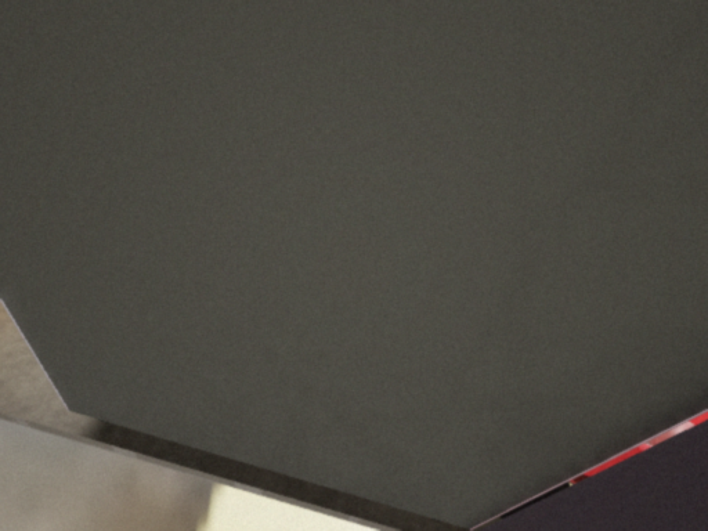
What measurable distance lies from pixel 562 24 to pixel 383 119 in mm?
152

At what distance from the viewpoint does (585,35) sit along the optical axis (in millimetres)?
257

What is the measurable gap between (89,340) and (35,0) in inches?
22.78

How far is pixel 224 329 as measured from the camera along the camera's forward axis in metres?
0.57

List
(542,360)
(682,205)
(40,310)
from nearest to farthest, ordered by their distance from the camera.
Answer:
(682,205), (542,360), (40,310)

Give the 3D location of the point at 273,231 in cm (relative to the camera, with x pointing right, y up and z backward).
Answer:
(-10.2, 4.3, -42.3)

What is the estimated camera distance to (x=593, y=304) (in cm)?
40.8

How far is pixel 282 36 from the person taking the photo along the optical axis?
292mm

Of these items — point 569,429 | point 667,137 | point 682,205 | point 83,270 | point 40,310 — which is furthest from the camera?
point 40,310

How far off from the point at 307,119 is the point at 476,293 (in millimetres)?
287

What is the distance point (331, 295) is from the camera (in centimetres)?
47.4

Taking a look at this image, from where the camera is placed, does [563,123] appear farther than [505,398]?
No

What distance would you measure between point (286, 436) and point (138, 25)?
77.5 cm

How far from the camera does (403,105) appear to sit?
12.17 inches

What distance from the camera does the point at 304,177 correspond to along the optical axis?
1.214 feet

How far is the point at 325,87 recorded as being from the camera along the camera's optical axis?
311 millimetres

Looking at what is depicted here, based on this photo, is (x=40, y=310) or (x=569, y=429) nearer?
(x=569, y=429)

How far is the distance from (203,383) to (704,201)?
80.1 centimetres

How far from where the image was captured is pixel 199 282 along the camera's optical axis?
1.656 ft

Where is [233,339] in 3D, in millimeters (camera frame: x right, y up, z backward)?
(-209, -128, -579)

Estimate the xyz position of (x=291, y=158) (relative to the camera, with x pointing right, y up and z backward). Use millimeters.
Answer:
(-67, 115, -359)

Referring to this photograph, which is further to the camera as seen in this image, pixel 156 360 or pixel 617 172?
pixel 156 360

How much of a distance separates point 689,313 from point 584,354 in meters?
0.12
